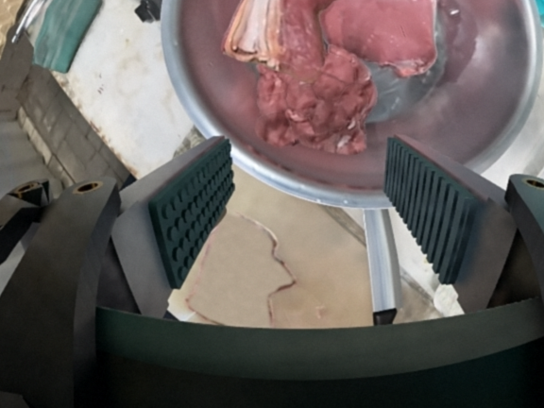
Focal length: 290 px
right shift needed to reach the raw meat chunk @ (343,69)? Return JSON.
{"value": true}
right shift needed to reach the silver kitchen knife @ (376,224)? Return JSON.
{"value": true}
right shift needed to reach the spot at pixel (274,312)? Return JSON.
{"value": false}
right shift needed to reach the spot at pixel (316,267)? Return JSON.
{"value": true}
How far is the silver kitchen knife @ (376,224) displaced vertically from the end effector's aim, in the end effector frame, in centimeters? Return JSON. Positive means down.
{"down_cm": 9.7}
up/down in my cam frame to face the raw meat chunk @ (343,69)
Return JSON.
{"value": "up"}
